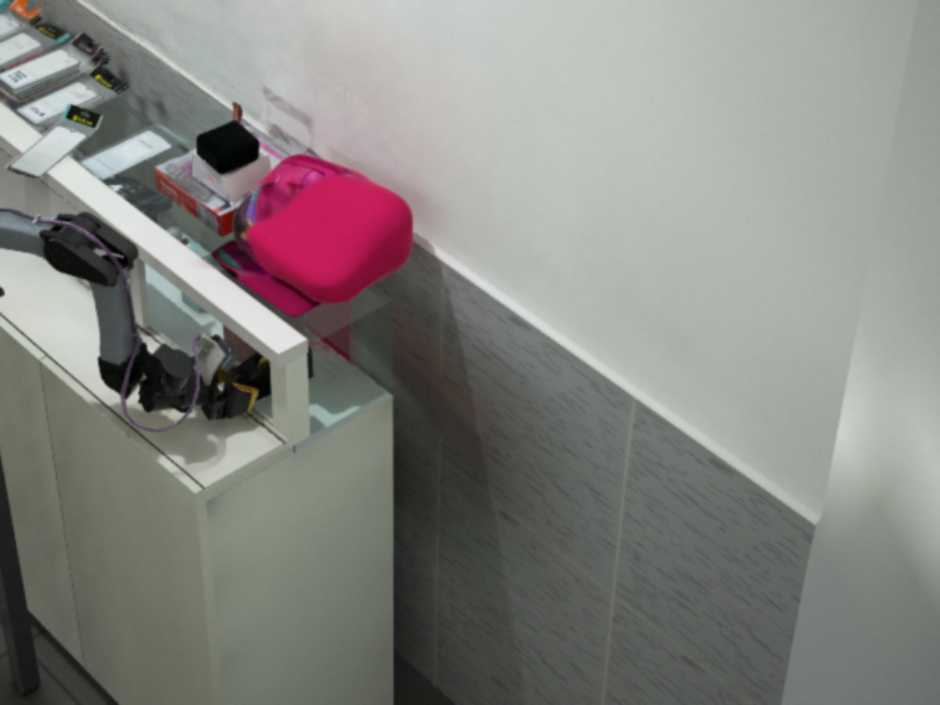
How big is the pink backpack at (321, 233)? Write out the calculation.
Actual size ~ 27.6 cm
Edge pixels: (274, 305), (362, 173)
Apparent size = sqrt((362 - 274)**2 + (305 - 173)**2) = 159 px
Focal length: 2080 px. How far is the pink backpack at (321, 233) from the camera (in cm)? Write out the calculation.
Distance from the camera = focal length * actual size / apparent size = 2080 * 27.6 / 159 = 361.1 cm
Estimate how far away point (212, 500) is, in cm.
352.3
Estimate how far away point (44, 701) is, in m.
4.309
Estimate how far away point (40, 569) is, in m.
4.270
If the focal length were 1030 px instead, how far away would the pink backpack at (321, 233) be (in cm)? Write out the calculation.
Distance from the camera = focal length * actual size / apparent size = 1030 * 27.6 / 159 = 178.8 cm
